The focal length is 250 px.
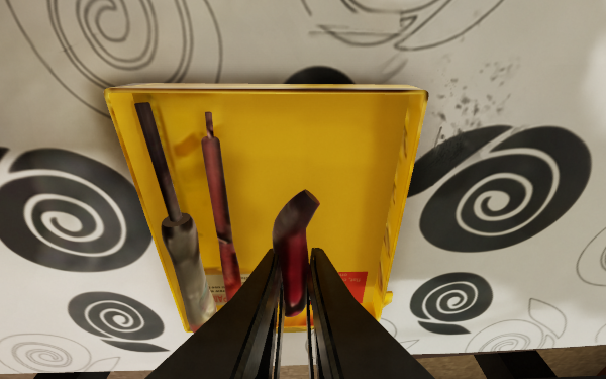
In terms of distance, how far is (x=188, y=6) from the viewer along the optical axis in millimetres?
79

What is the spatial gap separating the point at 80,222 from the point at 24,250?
37 mm

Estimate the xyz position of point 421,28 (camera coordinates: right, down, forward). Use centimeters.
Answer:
(4.0, -5.5, 8.3)

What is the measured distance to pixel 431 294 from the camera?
14.9cm

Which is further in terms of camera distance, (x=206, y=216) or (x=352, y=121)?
(x=206, y=216)

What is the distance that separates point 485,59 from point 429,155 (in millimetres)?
38

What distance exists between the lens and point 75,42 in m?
0.084

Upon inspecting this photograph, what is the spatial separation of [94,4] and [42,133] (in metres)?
0.055

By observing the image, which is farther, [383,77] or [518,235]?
[518,235]

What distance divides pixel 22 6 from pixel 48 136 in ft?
0.143

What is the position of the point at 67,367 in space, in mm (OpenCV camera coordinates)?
(-162, 122, 180)

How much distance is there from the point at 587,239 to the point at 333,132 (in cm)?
15.0

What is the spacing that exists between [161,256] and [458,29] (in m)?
0.145

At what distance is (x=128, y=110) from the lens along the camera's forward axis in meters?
0.088

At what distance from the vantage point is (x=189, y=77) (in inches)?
3.53

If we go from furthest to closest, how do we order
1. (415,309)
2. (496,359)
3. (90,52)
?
(496,359) → (415,309) → (90,52)

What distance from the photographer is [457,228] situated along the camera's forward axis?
0.125 meters

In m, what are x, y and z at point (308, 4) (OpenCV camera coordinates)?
(0.002, -0.060, 0.079)

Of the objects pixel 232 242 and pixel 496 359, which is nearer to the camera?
pixel 232 242

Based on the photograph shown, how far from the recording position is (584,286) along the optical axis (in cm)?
14.7

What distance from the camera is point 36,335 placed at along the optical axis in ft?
0.529

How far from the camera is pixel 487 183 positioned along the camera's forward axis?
0.368 feet

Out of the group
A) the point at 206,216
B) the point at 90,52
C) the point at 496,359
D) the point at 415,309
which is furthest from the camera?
the point at 496,359
